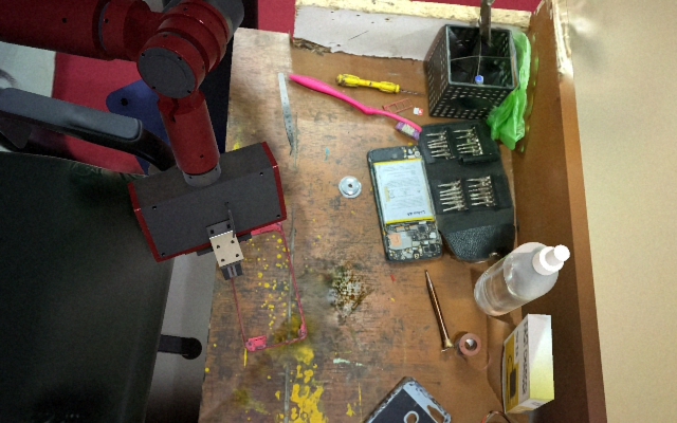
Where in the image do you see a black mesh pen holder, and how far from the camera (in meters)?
(455, 60), 0.823 meters

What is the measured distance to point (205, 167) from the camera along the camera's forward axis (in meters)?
0.633

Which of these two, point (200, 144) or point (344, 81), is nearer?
point (200, 144)

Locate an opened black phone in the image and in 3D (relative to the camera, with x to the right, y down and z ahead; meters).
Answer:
[390, 192], at (0.068, -0.024, 0.842)

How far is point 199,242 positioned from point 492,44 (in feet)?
1.546

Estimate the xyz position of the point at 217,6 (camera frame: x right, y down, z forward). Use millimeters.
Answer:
(-111, -188, 597)

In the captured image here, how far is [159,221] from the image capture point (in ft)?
2.154

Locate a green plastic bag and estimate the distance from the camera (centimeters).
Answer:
(507, 129), 84.9 centimeters

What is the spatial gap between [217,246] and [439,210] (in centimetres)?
30.5

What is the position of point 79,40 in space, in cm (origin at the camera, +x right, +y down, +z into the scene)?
(-23.5, -15.6, 59.1)

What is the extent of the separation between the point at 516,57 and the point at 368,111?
203 mm

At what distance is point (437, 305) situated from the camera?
2.623 ft

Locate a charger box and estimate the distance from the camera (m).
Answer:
(536, 333), 0.671 m

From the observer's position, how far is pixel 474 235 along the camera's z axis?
82.6 cm

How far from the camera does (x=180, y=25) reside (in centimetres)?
56.4

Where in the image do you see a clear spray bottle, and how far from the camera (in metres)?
(496, 284), 0.734 metres

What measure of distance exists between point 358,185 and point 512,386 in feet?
1.011

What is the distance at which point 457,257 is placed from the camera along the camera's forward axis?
80.0 cm

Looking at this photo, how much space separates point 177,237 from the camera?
2.234 feet

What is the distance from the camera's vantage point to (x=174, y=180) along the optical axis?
66.1cm

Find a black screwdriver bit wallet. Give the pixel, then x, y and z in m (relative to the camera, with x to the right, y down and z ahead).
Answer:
(474,160), at (0.181, -0.069, 0.868)

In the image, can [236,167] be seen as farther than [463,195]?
No

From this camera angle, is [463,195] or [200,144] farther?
[463,195]
